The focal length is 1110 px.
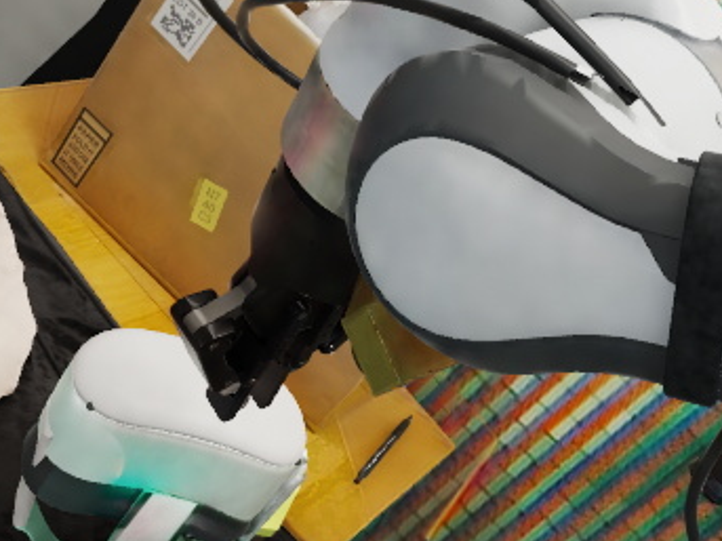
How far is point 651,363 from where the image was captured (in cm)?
29.8

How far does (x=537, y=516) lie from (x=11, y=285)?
0.829 metres

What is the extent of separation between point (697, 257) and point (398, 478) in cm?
88.9

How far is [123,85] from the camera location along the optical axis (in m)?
1.064

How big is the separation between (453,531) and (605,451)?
0.271m

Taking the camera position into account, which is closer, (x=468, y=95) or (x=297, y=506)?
(x=468, y=95)

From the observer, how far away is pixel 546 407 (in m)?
1.439

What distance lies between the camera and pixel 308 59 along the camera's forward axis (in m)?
0.977

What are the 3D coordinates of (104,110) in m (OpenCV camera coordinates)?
(-0.247, -0.154, 1.083)

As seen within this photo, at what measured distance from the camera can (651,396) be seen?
1.362 metres

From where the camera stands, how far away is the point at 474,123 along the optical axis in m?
0.302

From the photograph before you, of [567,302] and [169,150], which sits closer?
[567,302]

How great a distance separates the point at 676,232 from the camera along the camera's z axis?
280mm

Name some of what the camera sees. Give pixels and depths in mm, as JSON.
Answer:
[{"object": "dark grey rod", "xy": [379, 455], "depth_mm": 1126}, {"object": "headset", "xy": [175, 476], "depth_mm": 722}]

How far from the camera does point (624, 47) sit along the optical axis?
34.7cm

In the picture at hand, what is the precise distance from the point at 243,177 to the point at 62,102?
292 mm

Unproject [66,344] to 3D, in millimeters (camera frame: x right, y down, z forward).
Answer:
(-258, 65, 990)

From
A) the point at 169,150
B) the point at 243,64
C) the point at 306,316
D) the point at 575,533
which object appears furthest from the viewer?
the point at 575,533
